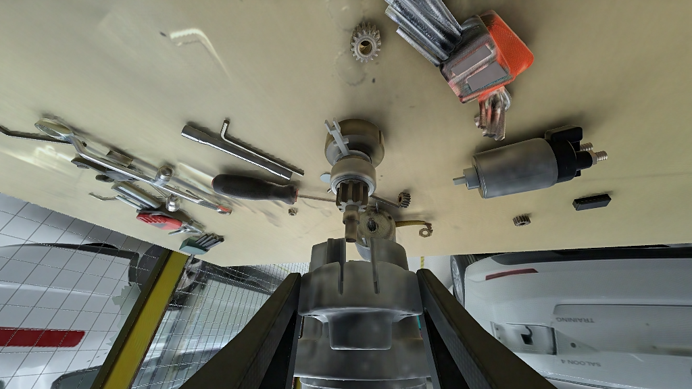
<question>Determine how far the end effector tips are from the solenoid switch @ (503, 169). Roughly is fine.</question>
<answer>around 19cm</answer>
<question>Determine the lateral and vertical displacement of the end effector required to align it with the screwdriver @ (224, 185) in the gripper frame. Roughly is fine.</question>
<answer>left 16cm / down 5cm</answer>
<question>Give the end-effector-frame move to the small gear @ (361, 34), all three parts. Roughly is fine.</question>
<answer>right 0cm / up 10cm / forward 11cm</answer>
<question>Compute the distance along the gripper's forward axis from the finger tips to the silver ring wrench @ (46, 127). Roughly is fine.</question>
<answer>around 16cm</answer>
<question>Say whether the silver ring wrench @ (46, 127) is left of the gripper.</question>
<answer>yes</answer>
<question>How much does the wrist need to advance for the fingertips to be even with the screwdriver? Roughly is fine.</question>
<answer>around 17cm</answer>
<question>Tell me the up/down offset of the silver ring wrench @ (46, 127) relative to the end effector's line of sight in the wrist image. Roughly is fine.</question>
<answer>up 3cm</answer>
